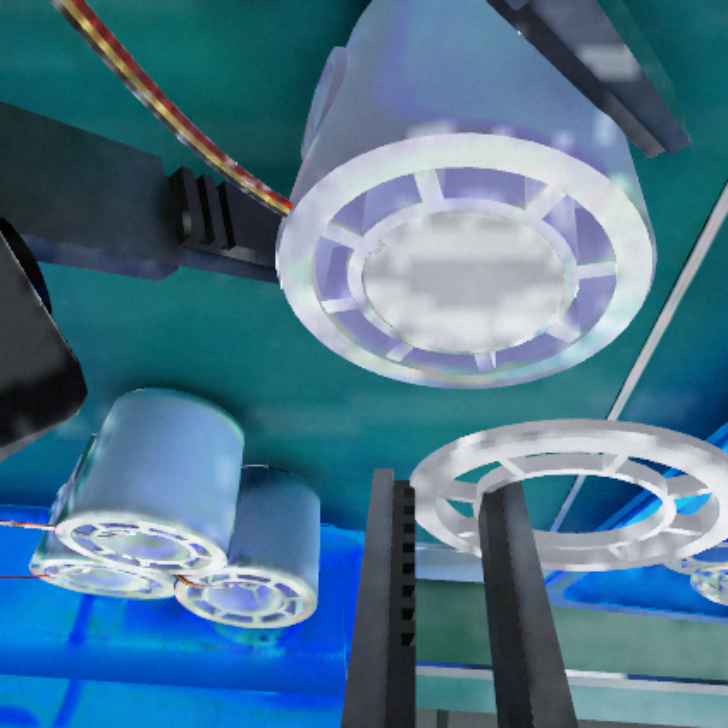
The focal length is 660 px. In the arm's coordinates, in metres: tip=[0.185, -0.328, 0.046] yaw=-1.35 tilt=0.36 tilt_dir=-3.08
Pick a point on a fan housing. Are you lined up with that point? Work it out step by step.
Fan housing: pixel (123, 479)
Spot straight below the gripper: (457, 203)
Offset right in the picture ≈ -0.104 m
Offset up in the picture ≈ -0.086 m
Picture right, in the arm's axes = (cos(yaw), sin(yaw)) = (cos(-1.35), sin(-1.35)) = (0.219, -0.976)
Picture up, in the arm's axes = (-sin(yaw), cos(yaw)) = (0.976, 0.219)
Move = offset right * picture right + offset up * picture up = -0.104 * (0.219, -0.976) + (-0.086) * (0.976, 0.219) = (-0.107, 0.083) m
Goal = tip + move = (0.185, -0.328) + (-0.107, 0.083) = (0.078, -0.245) m
Distance to move = sqrt((-0.107)^2 + 0.083^2) = 0.135 m
Lined up (within 0.02 m)? 0.135 >= 0.02, so no
